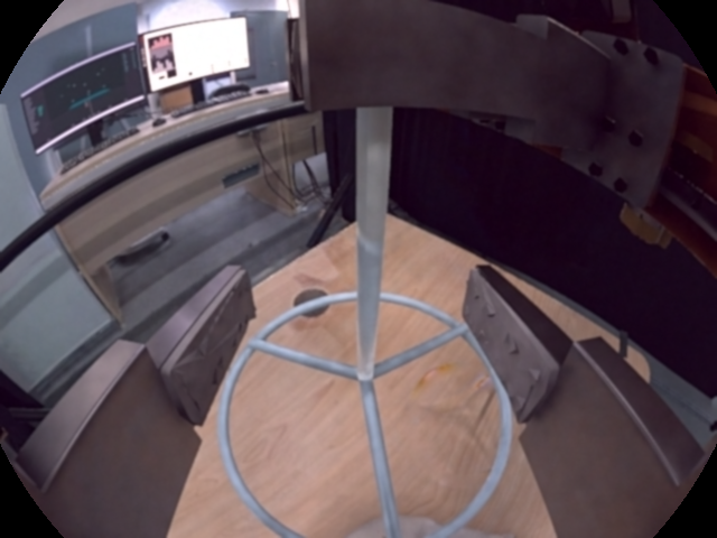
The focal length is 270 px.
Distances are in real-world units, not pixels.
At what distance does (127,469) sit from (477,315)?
7.5cm

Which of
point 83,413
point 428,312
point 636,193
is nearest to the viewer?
point 83,413

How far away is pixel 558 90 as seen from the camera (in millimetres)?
34

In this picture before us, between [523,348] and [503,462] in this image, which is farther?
[503,462]

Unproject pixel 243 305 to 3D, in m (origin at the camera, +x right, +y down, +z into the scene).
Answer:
(-0.029, 0.009, 0.064)

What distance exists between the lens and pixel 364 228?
2.18 inches

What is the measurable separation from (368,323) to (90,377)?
0.07 meters

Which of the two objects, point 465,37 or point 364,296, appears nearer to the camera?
point 465,37

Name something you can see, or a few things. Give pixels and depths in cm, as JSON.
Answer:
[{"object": "white wire hook stand", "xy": [378, 138], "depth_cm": 4.3}]

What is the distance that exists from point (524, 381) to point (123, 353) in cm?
6.5

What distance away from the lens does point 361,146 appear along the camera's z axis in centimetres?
4.5

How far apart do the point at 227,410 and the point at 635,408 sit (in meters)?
0.14

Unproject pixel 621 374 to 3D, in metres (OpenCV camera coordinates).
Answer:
(0.035, 0.014, 0.023)

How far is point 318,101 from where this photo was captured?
0.096ft

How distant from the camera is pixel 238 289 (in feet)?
0.20

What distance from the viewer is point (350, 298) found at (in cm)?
15.8

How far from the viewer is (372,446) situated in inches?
3.34

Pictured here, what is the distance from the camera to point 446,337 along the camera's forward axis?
0.12 meters
